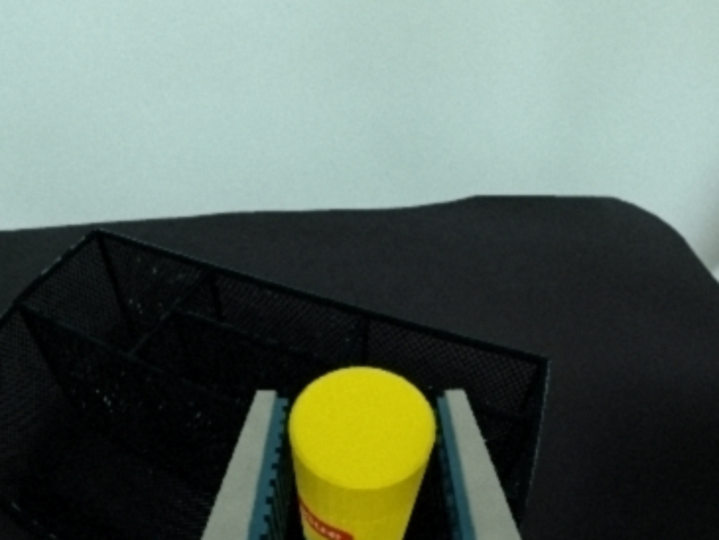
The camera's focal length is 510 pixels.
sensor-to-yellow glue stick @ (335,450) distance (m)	0.10
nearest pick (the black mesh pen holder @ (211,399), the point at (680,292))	black mesh pen holder @ (211,399)
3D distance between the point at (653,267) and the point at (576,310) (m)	0.11
